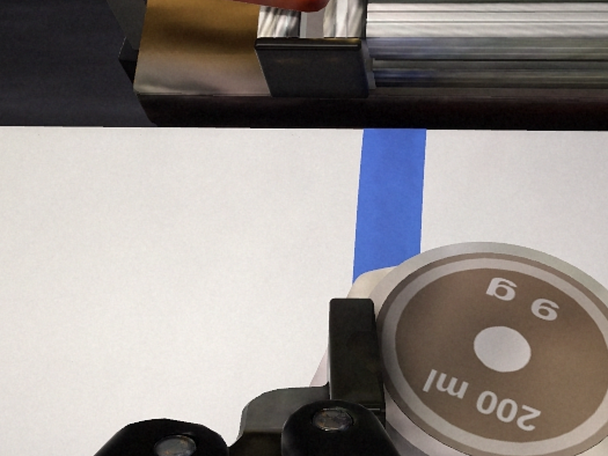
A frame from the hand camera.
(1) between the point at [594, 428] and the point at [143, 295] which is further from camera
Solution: The point at [143, 295].
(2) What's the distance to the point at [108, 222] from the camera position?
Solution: 15 inches.
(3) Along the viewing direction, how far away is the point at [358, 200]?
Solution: 15 inches.
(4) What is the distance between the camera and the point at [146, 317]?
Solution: 15 inches.
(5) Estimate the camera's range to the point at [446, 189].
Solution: 15 inches.
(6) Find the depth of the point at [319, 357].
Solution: 14 inches.
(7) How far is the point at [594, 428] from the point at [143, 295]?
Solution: 10 inches.
